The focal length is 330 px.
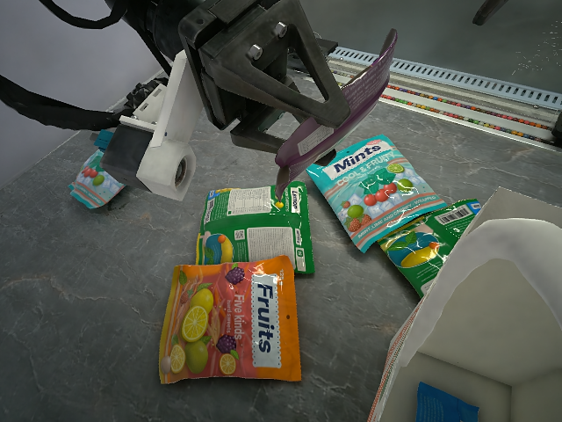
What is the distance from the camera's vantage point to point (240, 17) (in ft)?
0.617

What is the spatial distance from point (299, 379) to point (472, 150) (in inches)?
15.67

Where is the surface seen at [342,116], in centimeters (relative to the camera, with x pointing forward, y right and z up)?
(19.3, 3.6, 5.5)

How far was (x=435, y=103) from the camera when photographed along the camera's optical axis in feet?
1.850

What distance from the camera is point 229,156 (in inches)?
22.26

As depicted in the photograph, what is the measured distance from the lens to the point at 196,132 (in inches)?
24.38

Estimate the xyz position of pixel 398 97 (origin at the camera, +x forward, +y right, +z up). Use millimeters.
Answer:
(589, 208, 202)

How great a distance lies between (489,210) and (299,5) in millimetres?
153

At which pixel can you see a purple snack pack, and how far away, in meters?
[376,78], 0.214 meters

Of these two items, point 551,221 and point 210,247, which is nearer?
point 551,221

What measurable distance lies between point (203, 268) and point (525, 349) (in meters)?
0.325

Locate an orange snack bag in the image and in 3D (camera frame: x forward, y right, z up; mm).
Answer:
(230, 323), at (361, -55, -122)

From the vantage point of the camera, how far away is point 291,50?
2.242ft

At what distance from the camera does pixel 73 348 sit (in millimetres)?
408

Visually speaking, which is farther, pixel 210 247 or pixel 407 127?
pixel 407 127

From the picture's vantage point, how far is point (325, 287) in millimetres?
400

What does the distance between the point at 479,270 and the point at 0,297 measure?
592 mm

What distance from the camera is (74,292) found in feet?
1.495

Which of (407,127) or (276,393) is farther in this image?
(407,127)
